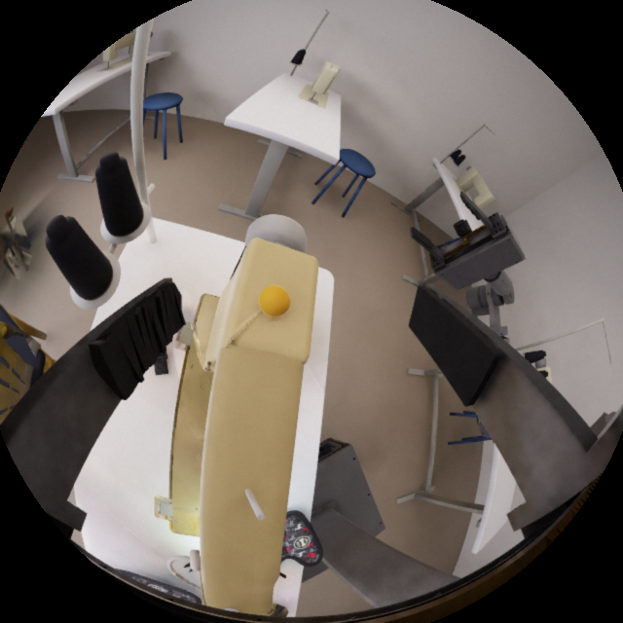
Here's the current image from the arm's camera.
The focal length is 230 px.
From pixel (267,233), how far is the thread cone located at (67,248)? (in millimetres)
219 mm.
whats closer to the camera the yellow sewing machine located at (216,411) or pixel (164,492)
The yellow sewing machine located at (216,411).
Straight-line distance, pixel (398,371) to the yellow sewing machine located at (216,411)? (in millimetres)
1541 mm.
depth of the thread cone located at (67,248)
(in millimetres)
122 mm.
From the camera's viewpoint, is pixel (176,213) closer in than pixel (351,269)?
Yes.
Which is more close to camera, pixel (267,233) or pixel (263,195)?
Pixel (267,233).
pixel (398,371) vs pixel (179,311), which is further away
Pixel (398,371).
